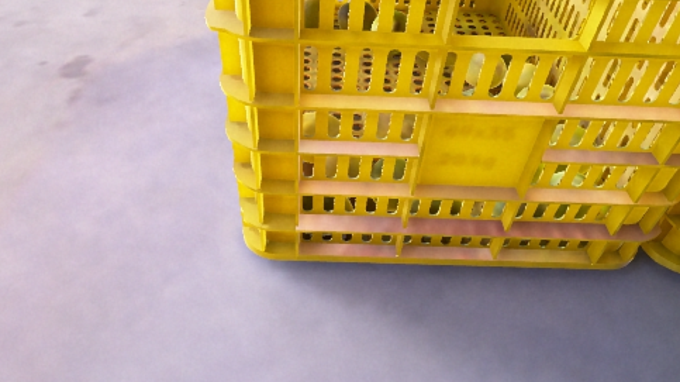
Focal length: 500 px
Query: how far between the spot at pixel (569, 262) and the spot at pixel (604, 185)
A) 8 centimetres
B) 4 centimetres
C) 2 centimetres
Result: A
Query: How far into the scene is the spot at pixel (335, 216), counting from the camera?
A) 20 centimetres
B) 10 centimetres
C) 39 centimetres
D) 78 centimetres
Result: C
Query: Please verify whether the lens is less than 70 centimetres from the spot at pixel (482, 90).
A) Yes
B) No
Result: A
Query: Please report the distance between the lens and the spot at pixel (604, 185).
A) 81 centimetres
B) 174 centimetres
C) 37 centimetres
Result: C
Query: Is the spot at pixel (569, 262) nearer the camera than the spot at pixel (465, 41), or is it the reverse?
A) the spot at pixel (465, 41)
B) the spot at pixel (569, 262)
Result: A
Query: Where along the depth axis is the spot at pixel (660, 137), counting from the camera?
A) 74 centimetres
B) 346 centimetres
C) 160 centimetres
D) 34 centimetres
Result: D
